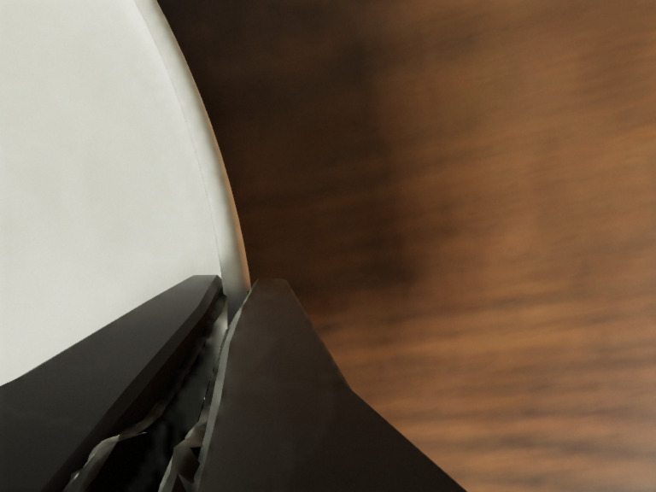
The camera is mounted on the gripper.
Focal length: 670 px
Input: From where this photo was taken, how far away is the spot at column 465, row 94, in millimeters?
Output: The spot at column 465, row 94 sits about 113 mm away.
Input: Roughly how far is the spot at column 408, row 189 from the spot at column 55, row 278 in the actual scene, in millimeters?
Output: Around 58 mm.
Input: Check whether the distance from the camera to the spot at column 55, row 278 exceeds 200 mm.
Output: No
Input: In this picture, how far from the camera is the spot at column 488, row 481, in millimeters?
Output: About 112 mm from the camera.
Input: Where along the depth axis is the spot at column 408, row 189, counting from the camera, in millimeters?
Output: Roughly 116 mm.
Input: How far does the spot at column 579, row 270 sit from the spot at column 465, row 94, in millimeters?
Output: Close to 35 mm.
